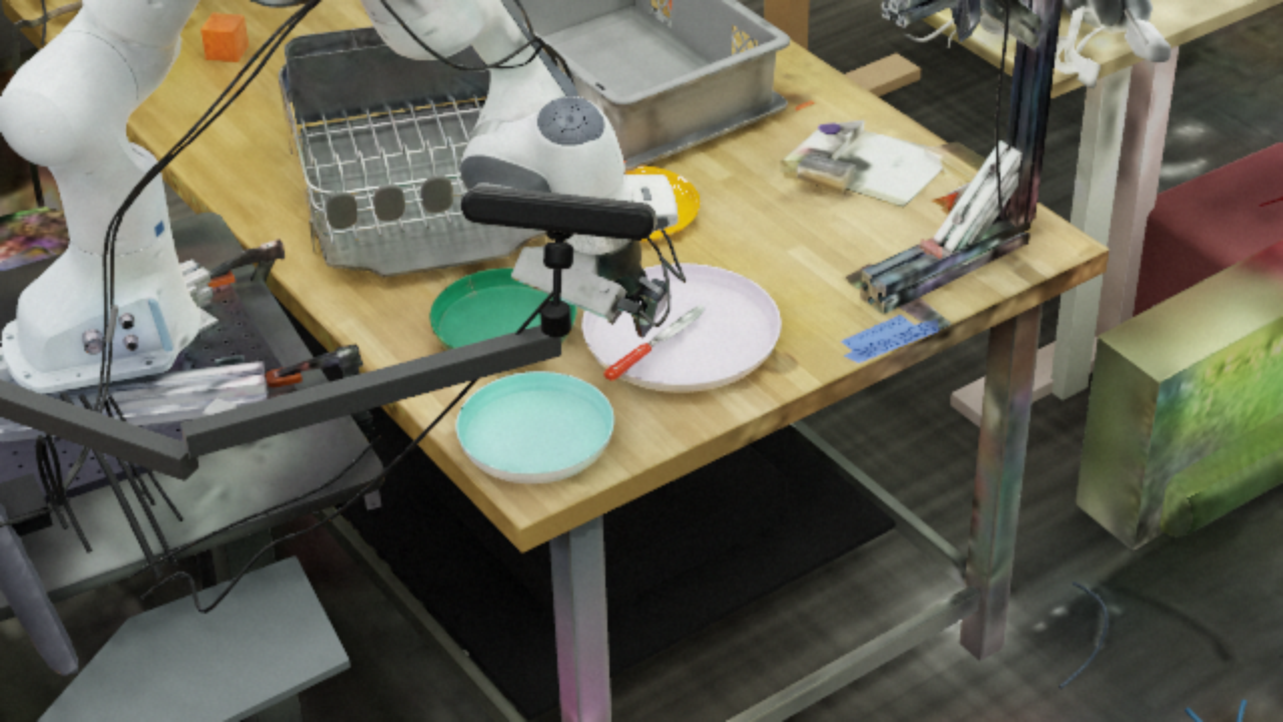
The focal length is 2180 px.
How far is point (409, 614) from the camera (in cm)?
316.6
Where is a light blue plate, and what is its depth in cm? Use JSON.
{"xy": [494, 426], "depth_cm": 256.3}
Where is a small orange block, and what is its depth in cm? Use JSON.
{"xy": [225, 45], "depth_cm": 322.1}
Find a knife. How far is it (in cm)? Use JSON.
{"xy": [692, 315], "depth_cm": 271.3}
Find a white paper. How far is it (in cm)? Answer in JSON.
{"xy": [903, 167], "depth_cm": 297.0}
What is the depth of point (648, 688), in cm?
320.8
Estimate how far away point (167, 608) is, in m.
2.395
